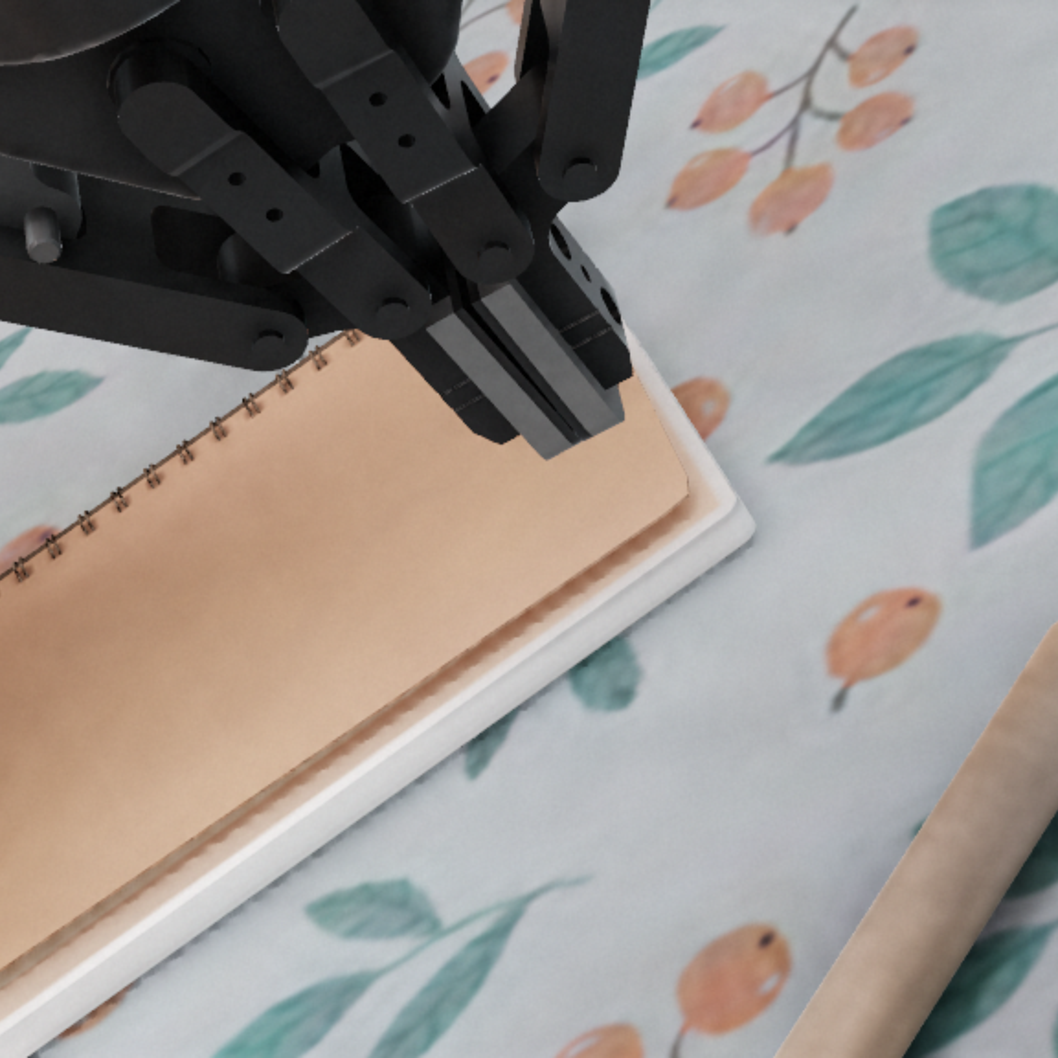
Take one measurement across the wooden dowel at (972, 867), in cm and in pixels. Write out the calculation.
Actual span ~ 1.6 cm
Opposite edges: (918, 833), (1006, 889)
Span in pixels = sqrt((1006 - 918)**2 + (889 - 833)**2) = 104 px
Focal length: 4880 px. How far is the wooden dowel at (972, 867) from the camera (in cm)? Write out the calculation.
Distance from the camera = focal length * actual span / span in pixels = 4880 * 1.6 / 104 = 75.1 cm
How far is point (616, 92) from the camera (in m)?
0.695
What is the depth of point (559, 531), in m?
0.907
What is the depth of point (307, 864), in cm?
89.9
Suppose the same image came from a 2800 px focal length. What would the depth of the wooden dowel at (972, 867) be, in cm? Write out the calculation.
Distance from the camera = focal length * actual span / span in pixels = 2800 * 1.6 / 104 = 43.1 cm
